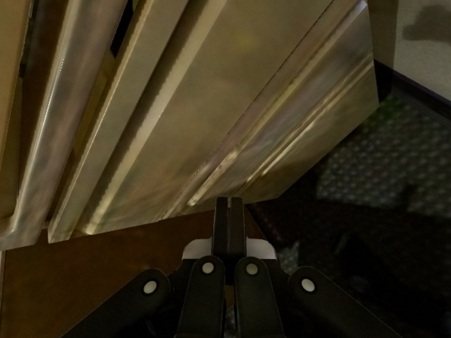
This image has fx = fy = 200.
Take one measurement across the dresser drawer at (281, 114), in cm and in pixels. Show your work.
True size ≈ 38.0 cm
Opposite edges: (205, 211), (368, 5)
Size in the image = √((368 − 205)² + (211 − 5)²) = 263 px
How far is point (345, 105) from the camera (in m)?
0.38
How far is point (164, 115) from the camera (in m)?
0.17
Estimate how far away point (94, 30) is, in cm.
10.8
